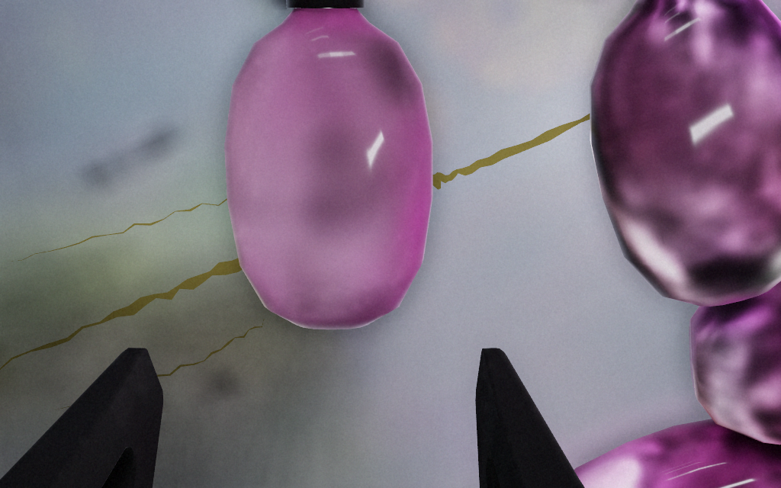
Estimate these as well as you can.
Should the jaws be shifted right to match up with the spot at pixel (378,99)?
yes

Tell me the along-axis distance from the gripper's tips to the pink bottle at (345,117). [mm]
37 millimetres

Along the approach direction, how far must the gripper still advance to reach the spot at pixel (437,59) in mm?
59 millimetres

